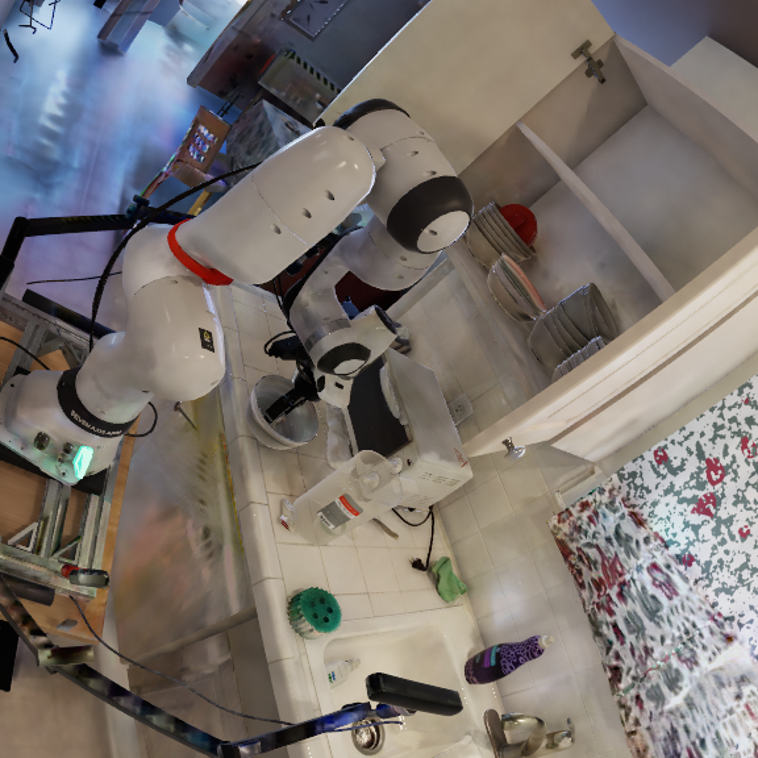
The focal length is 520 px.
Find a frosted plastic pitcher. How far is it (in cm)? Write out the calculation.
Position in the image: (340, 509)
Opposite edges: (297, 530), (394, 468)
Apparent size = sqrt((394 - 297)^2 + (530 - 468)^2) = 115 px
Physical size ≈ 23.3 cm
Distance from the camera = focal length * physical size / apparent size = 520 * 23.3 / 115 = 105.4 cm
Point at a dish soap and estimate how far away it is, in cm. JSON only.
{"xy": [482, 667], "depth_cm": 105.7}
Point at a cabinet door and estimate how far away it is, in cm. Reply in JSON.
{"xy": [546, 425], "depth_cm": 75.7}
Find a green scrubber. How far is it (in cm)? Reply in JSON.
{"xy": [321, 617], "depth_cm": 88.6}
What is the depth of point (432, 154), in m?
0.535
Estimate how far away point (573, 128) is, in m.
1.199
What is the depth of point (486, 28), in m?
0.979
